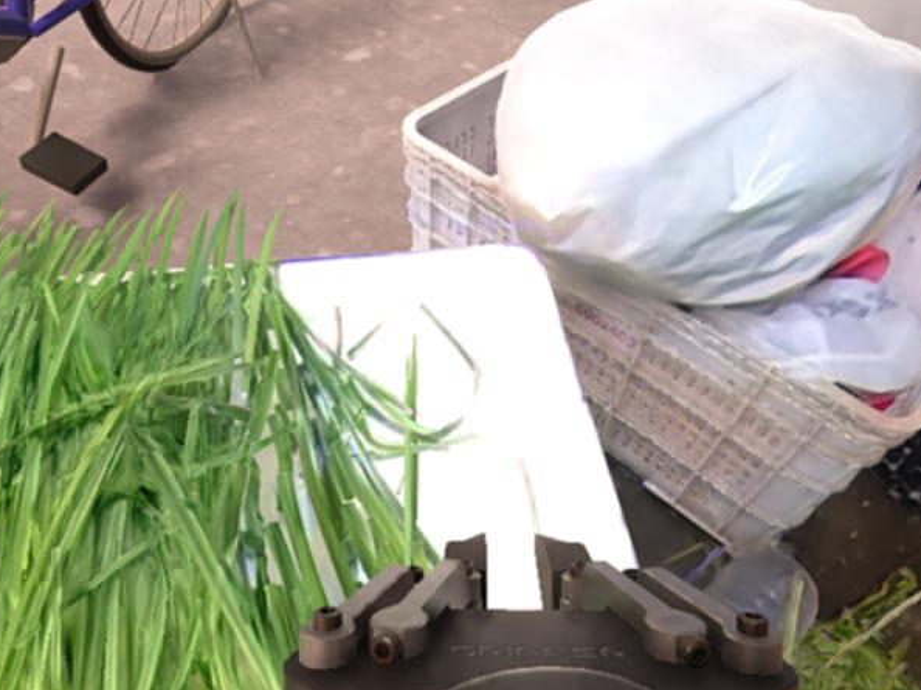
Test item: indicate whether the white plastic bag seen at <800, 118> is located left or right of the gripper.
right
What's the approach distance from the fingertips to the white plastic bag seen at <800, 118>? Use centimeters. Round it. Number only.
20
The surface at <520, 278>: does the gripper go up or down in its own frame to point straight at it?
up
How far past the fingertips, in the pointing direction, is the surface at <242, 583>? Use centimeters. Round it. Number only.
7
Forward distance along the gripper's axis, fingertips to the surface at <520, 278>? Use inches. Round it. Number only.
9
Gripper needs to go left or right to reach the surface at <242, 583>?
left
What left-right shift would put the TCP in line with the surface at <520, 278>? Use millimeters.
right by 17
